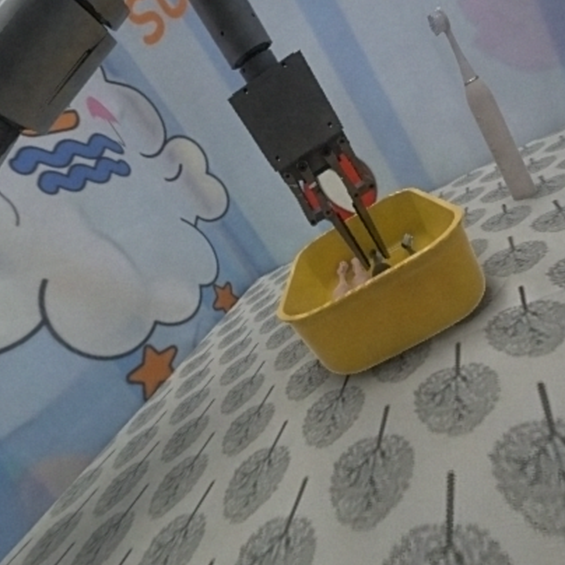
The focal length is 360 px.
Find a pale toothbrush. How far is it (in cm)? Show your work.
Pixel: (520, 190)
Endpoints: (471, 80), (526, 198)
Size in pixels = √((526 - 471)² + (198 - 80)²) = 130 px
Physical size ≈ 13.5 cm
Distance from the camera = focal length × physical size / size in pixels = 360 × 13.5 / 130 = 37.4 cm
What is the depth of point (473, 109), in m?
0.365
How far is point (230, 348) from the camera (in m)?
0.486
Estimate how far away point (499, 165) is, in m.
0.379
